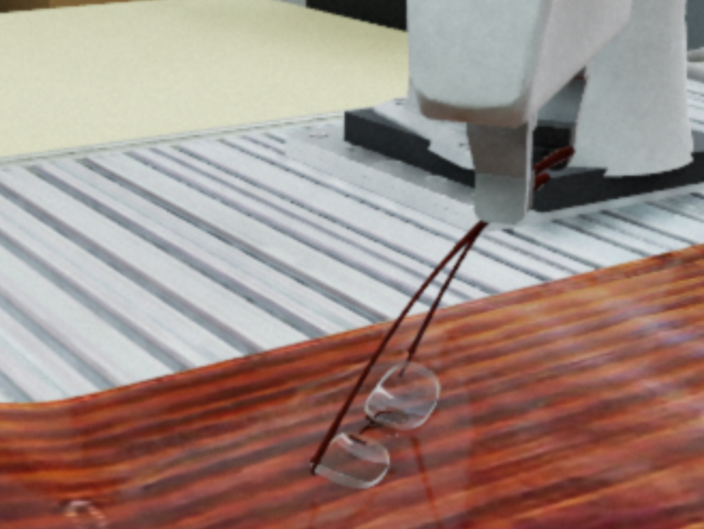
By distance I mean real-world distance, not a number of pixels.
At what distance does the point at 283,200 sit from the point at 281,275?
0.485ft

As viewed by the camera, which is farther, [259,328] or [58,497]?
[259,328]

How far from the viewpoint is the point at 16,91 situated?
1.380 m

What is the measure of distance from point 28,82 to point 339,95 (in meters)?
0.310

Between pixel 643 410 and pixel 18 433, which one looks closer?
pixel 18 433

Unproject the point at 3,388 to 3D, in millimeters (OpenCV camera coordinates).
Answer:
(-167, 60, 679)

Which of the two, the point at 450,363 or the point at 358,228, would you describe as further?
the point at 358,228

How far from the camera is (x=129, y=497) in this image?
556 millimetres

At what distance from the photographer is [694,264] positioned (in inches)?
33.54

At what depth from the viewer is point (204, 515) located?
1.794 ft

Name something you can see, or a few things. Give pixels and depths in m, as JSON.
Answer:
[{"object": "glasses", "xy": [414, 390], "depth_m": 0.651}]

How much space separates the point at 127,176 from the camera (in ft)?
3.266

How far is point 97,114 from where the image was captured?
1.295 meters

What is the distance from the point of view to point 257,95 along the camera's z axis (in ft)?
4.547

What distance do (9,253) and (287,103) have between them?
56.0cm

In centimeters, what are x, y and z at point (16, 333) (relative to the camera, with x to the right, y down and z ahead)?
(-16.9, 3.5, 71.5)

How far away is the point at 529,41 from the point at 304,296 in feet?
1.172

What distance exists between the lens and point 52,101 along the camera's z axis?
4.395ft
